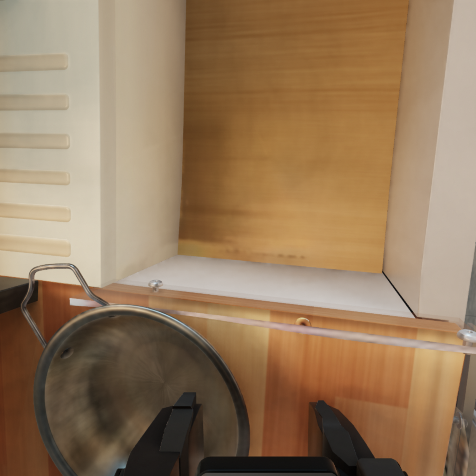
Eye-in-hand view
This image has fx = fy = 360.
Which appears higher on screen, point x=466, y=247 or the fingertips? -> Point x=466, y=247.
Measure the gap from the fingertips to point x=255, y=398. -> 2.6 cm.
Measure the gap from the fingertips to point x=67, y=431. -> 9.1 cm.
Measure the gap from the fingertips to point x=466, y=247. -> 11.0 cm.
